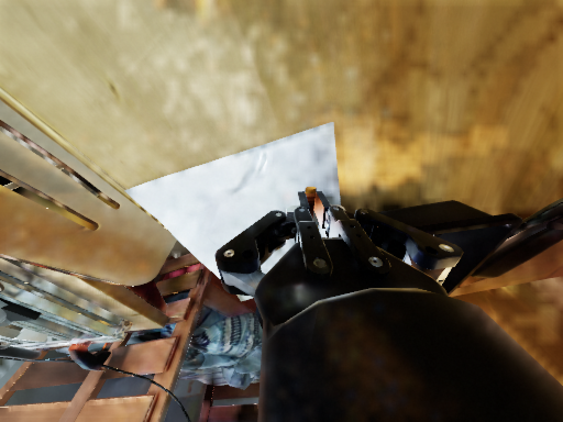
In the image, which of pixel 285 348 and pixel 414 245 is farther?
pixel 414 245

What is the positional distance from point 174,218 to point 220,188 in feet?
0.249

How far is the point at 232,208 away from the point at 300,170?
89 millimetres

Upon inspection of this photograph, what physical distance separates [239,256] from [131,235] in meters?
0.273

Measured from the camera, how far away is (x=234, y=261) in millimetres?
82

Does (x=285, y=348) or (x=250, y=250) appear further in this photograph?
(x=250, y=250)

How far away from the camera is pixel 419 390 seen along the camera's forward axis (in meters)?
0.026

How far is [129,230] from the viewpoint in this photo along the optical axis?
255mm

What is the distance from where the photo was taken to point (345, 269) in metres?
0.079

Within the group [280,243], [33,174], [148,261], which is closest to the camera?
[280,243]

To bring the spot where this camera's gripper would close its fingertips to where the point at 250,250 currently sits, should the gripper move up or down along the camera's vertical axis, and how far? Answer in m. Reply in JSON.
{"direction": "down", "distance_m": 0.032}

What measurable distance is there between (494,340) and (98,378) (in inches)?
63.32

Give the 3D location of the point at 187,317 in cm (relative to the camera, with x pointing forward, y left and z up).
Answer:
(96.8, 54.9, -61.9)

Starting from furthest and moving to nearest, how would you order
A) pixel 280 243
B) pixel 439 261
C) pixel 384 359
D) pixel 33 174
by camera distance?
pixel 33 174 > pixel 280 243 > pixel 439 261 > pixel 384 359

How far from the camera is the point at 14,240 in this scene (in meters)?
0.172

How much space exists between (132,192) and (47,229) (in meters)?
0.120

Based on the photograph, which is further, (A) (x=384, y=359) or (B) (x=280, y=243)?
(B) (x=280, y=243)

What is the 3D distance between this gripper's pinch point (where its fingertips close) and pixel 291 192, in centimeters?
2.2

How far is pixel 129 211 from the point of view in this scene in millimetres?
259

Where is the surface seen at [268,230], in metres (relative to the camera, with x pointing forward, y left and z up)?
(0.109, 0.008, -0.013)

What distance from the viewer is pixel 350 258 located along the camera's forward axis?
85mm

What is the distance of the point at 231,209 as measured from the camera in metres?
0.194

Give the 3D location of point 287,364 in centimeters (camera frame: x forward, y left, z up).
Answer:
(3.9, -0.1, -3.6)

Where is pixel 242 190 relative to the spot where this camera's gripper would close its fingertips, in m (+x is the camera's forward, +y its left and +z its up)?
(0.004, 0.070, 0.011)

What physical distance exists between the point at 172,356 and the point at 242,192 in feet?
3.666

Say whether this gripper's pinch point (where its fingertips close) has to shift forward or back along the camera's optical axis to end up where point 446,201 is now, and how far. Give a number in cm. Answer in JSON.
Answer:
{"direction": "forward", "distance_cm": 1.9}

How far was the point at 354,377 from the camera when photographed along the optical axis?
3.0 cm
